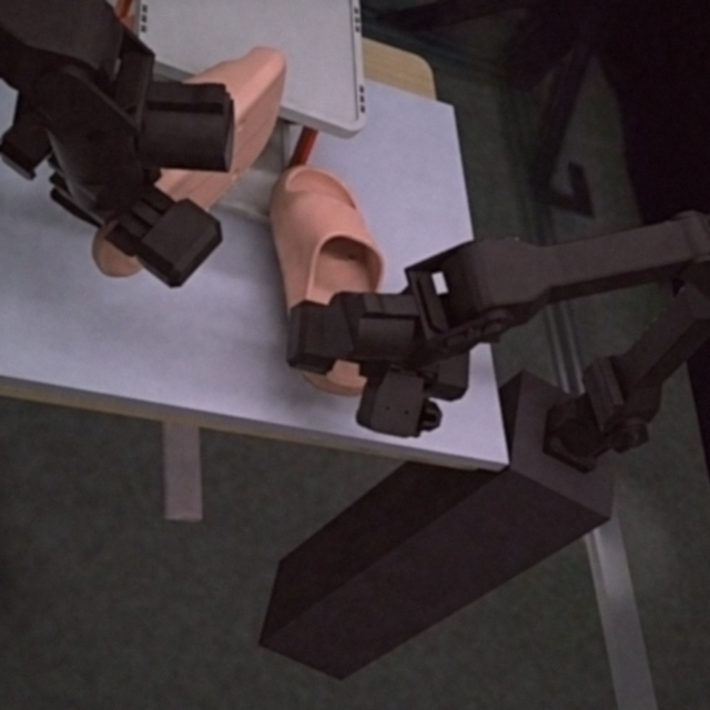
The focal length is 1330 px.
I'd like the distance from the camera to the spot at x=68, y=170. Report lengths in meters. Answer in JSON.

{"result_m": 0.963}

how far away is the spot at x=77, y=85 from the camera in this shot
Report lengths in meters. Answer in JSON.

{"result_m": 0.865}

What distance is the spot at x=43, y=383 from the camera at? Report lengths in meters. Answer in JSON.

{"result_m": 1.212}

Can you tell me whether the spot at x=458, y=316 or the spot at x=516, y=404 is closer to the camera? Answer in JSON.

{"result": "spot at x=458, y=316"}

I'd like the distance from the camera to the spot at x=168, y=507. Report lengths in meters. Answer in JSON.

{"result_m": 1.928}

Report the depth value at the spot at x=709, y=269. Report lengths in meters. Answer in JSON.

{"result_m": 1.128}

